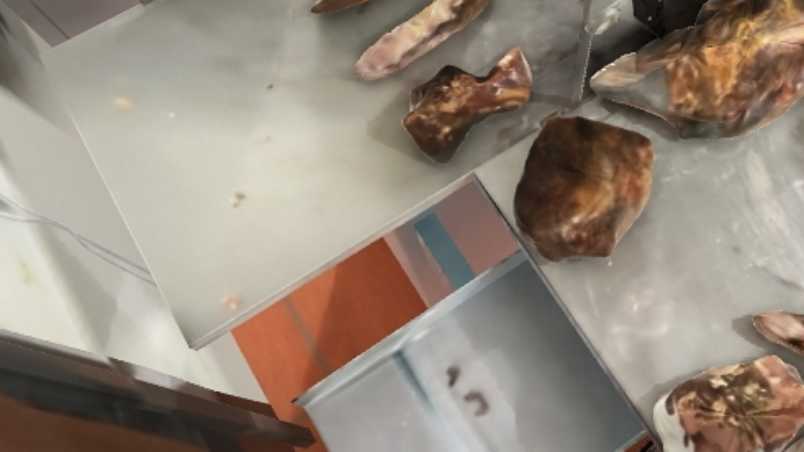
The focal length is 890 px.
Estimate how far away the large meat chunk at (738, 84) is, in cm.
102.2
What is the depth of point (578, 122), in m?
0.943
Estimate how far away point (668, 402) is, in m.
0.865
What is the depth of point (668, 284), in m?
0.932
